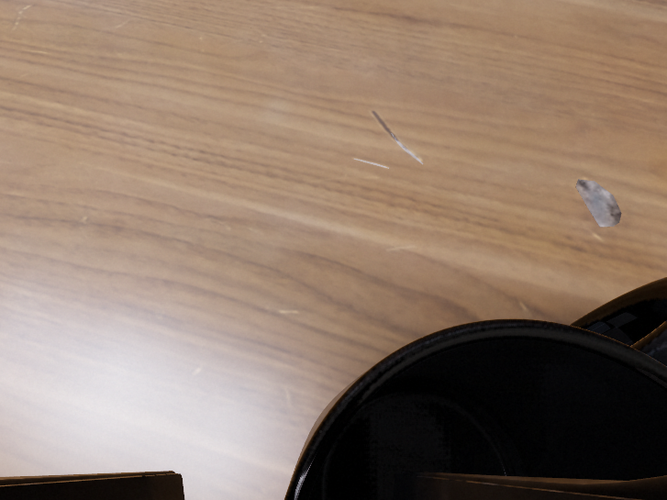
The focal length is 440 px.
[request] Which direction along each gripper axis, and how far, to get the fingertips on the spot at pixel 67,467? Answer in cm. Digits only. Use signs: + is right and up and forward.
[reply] (-9.4, -6.2, 7.4)
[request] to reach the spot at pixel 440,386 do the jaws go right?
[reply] yes
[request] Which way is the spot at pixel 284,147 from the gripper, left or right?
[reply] left
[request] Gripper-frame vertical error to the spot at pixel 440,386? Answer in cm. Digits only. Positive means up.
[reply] -3.1
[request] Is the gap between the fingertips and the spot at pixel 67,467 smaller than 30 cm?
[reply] yes
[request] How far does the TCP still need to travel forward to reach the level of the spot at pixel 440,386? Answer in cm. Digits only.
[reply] 8.4
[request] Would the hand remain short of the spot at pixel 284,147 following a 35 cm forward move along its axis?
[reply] no
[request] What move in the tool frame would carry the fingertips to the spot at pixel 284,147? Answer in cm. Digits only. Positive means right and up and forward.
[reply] (-1.0, 5.9, 16.1)
